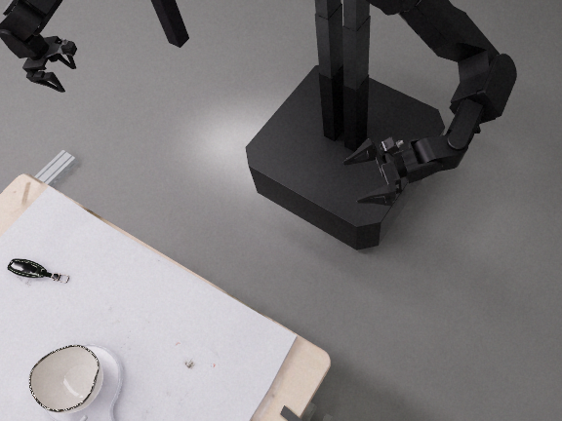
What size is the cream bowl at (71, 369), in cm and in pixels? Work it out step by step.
Physical size ≈ 14.0 cm
Edge pixels: (52, 351), (81, 410)
Size in the image = √((81 − 52)² + (410 − 351)²) = 66 px
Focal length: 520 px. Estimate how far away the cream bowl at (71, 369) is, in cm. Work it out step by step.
Distance = focal length × physical size ÷ size in the image = 520 × 14.0 ÷ 66 = 110.3 cm
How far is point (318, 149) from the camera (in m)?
1.962
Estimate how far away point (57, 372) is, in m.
1.107
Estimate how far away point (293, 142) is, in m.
1.982
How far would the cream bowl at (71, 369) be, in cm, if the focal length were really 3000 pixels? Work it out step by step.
Distance = focal length × physical size ÷ size in the image = 3000 × 14.0 ÷ 66 = 636.4 cm
